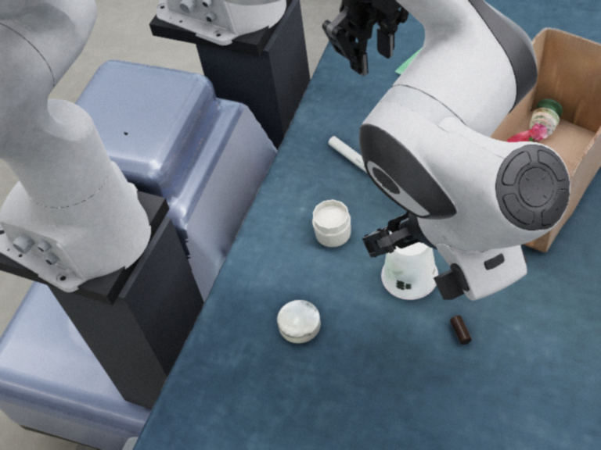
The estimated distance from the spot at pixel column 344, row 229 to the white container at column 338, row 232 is 10 mm.
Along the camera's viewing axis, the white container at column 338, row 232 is 1093 mm out.
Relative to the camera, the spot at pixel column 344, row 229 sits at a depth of 1097 mm.
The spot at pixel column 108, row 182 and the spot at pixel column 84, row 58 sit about 1641 mm from each other.
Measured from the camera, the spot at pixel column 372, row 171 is 724 mm away.
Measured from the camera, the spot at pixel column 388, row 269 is 1043 mm away.
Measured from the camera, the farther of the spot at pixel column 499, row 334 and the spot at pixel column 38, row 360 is the spot at pixel column 38, row 360.
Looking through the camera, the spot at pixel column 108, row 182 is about 1029 mm away.
